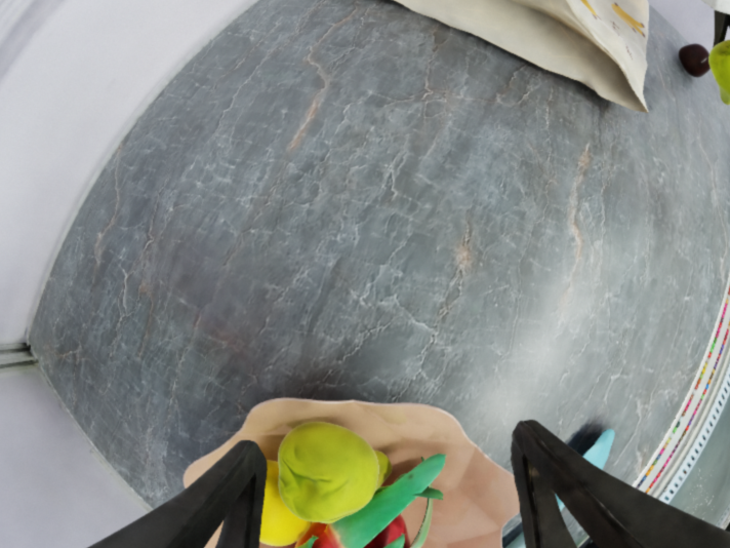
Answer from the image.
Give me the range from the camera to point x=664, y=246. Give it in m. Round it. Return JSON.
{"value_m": 0.23}
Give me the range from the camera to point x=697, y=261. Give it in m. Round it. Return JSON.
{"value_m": 0.23}
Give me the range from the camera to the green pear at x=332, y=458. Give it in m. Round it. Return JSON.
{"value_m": 0.15}
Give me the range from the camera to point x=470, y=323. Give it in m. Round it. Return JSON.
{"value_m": 0.23}
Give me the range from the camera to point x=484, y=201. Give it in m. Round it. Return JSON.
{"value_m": 0.24}
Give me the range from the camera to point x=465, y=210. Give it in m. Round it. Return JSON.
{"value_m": 0.24}
